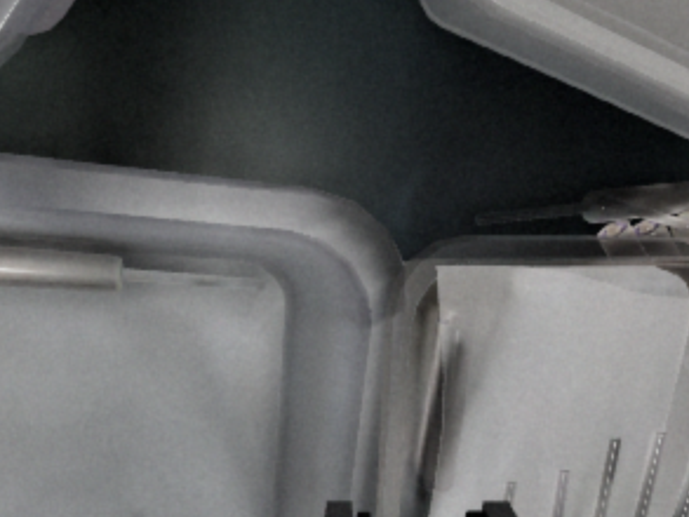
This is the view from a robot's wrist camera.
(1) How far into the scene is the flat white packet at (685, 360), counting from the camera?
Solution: around 12.1 cm
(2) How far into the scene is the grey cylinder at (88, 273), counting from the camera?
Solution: around 13.3 cm
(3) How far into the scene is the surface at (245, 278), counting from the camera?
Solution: around 15.0 cm
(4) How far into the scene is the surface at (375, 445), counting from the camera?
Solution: around 12.0 cm
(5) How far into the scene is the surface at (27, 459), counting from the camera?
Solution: around 14.7 cm
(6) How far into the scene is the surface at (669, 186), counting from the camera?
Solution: around 17.2 cm
